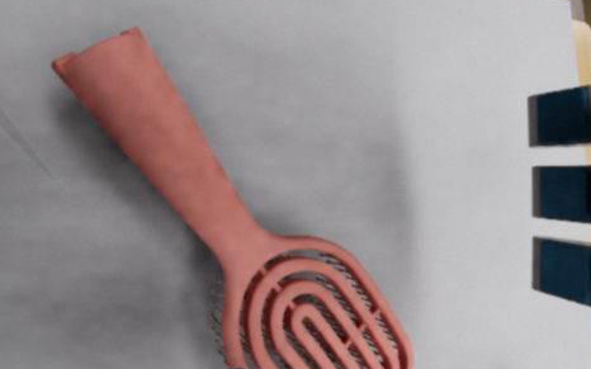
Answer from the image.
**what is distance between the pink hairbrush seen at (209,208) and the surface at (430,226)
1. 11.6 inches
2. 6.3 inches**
2

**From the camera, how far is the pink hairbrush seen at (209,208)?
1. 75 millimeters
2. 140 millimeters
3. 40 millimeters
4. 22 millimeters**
2

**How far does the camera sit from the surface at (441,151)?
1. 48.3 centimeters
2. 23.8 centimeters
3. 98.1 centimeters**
2

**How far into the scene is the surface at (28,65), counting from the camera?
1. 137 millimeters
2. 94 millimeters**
1

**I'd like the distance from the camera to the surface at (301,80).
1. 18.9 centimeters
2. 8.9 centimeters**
1

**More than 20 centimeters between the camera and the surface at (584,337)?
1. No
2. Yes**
2

